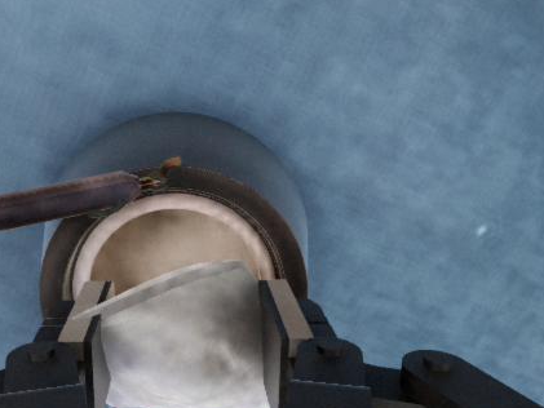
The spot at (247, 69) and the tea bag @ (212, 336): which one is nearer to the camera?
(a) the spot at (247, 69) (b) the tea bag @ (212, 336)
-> (b)
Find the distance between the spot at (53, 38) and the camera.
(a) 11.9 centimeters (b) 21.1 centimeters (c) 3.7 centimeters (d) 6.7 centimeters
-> (b)
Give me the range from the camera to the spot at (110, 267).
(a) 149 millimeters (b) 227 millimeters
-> (b)
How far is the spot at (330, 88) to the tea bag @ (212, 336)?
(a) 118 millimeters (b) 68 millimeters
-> (a)
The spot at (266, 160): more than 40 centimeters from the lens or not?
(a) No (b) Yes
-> (a)
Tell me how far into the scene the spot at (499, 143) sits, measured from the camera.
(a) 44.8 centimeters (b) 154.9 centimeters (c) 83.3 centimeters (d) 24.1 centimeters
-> (d)
